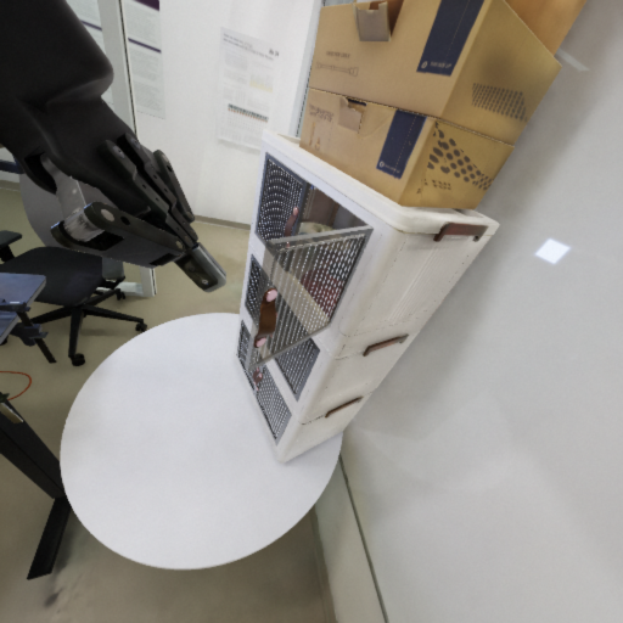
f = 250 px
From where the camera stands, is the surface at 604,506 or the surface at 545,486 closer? surface at 604,506
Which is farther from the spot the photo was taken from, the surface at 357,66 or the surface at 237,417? surface at 237,417
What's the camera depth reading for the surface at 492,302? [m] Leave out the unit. 0.507
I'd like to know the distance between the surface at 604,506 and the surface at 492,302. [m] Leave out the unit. 0.333
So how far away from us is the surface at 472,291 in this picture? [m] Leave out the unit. 0.547
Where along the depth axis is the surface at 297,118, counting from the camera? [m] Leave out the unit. 1.442
